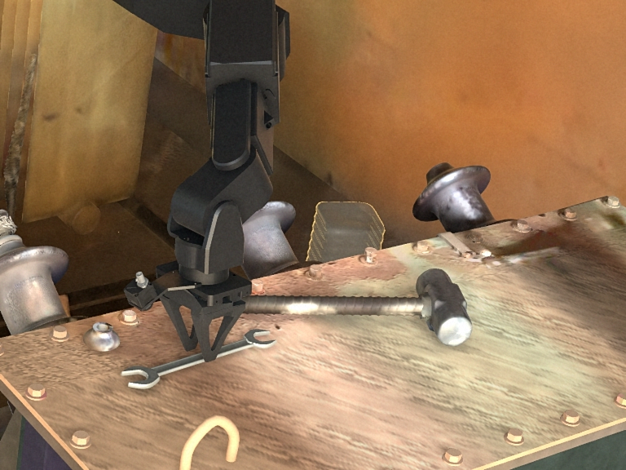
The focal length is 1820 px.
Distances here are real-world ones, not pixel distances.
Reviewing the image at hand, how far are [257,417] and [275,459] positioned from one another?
0.08 meters

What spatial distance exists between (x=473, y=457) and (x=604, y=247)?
60.2 centimetres

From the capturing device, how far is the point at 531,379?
2.20 m

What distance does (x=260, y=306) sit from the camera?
2.22 m

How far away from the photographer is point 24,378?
6.672 ft

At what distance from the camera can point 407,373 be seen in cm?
217.2

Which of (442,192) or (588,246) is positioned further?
(442,192)

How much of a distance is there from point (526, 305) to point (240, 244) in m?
0.49

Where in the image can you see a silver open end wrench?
(153, 374)

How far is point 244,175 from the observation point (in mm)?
2029

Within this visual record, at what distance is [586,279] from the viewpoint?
245.4cm

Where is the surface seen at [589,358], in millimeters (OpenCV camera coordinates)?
(345, 154, 2270)

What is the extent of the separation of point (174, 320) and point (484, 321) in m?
0.43

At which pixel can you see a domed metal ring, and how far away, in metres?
(100, 342), 2.102 metres

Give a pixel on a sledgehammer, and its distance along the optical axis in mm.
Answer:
[444, 320], 2217 mm

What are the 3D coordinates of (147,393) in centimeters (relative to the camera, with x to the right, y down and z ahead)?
(-18.6, 17.9, 204.9)

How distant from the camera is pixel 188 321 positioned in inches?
86.44

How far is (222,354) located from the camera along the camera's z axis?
2.13m

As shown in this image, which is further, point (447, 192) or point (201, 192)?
point (447, 192)

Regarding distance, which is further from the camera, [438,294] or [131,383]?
[438,294]
